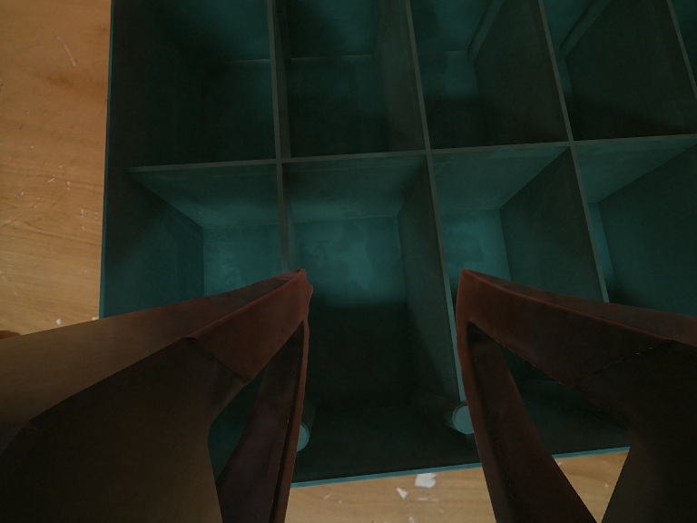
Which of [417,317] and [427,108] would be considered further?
[427,108]

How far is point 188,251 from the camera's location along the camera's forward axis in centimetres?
21.5

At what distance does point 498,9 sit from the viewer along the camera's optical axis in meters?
0.232

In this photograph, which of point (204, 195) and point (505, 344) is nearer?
point (505, 344)

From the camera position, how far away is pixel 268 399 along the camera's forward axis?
8.0cm

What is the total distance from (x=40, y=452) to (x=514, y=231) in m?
0.238

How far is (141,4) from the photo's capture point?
0.633 ft

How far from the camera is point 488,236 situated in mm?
247

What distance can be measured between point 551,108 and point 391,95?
0.083 metres

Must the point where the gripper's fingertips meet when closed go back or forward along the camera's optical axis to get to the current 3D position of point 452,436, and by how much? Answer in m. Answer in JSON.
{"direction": "forward", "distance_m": 0.069}

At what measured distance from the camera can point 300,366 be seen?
85 millimetres

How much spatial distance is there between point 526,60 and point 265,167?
13.6 centimetres

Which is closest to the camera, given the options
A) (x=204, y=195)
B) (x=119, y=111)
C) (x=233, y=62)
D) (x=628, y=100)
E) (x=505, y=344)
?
(x=505, y=344)

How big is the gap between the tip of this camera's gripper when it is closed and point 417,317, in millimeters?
122

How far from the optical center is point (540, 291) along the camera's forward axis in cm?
6.9

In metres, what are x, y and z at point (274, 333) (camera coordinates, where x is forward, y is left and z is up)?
(0.061, 0.010, -0.010)

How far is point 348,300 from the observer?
9.27 inches

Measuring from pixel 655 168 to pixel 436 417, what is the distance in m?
0.160

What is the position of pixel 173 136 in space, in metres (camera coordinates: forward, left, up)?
(0.212, 0.085, 0.061)

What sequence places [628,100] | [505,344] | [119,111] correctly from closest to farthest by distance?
1. [505,344]
2. [119,111]
3. [628,100]

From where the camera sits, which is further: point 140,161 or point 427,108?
point 427,108

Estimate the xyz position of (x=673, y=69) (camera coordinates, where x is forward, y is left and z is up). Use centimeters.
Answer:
(19.6, -14.6, 8.6)

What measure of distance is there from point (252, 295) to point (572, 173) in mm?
162

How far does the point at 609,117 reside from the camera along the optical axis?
24.0 centimetres

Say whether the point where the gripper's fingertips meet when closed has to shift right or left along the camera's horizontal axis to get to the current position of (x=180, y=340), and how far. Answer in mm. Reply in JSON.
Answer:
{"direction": "left", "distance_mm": 20}

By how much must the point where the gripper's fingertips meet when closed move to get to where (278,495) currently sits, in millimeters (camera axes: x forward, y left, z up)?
(-29, 17, -29)

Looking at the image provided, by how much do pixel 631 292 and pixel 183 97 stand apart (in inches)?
10.22
